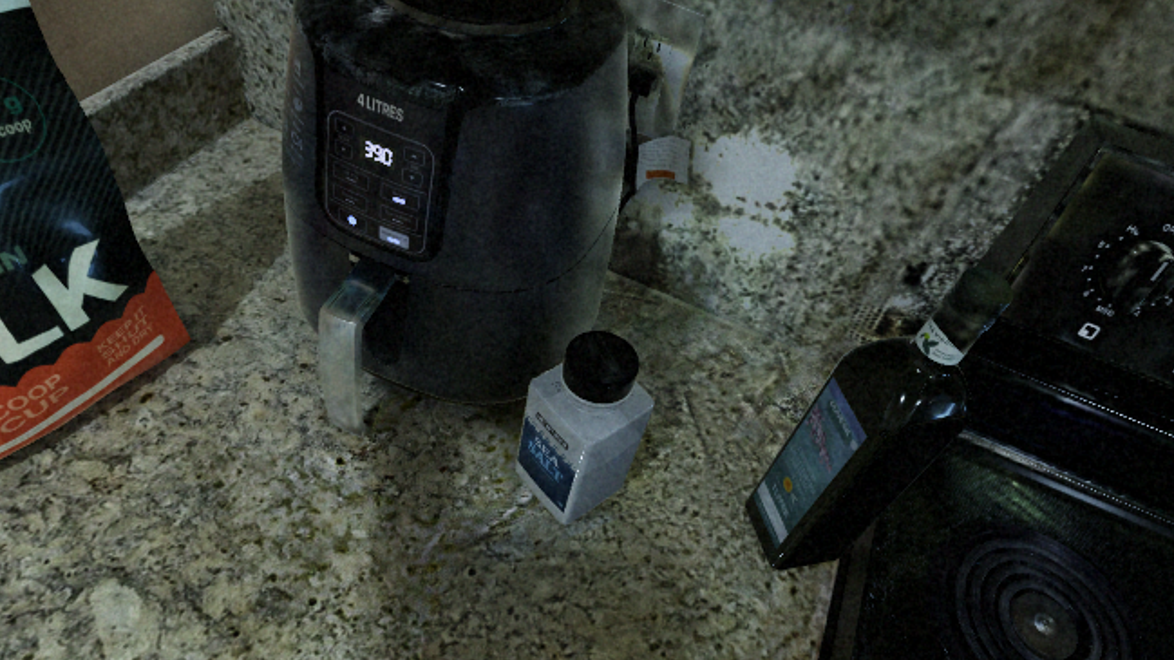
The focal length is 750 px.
[request] I'd like to know the width of the dark glass bottle located at x=919, y=396.
A) 16.1 in
B) 3.8 in
C) 7.8 in
[reply] B
[request] The air fryer basket and the black kitchen appliance located at x=487, y=94: which is further from the camera?
A) the black kitchen appliance
B) the air fryer basket
[reply] B
[request] What distance separates the dark glass bottle located at x=919, y=396 from the camera?
A) 39.5 in
B) 176.2 in
C) 83.4 in
D) 18.7 in
[reply] D
